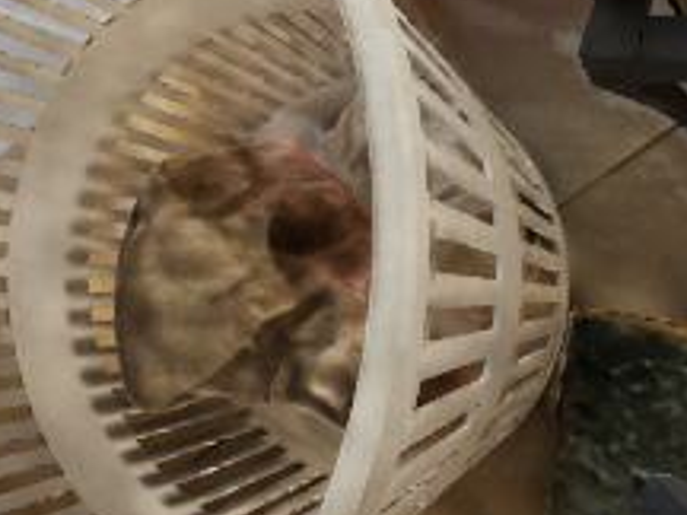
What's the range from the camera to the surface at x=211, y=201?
Somewhere near 44.5 cm.
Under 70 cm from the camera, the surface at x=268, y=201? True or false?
true
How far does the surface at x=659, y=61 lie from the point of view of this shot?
It's 31.6 cm away.
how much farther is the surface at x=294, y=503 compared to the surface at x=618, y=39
12.4 cm farther.
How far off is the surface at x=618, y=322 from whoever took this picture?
About 42.6 cm from the camera.
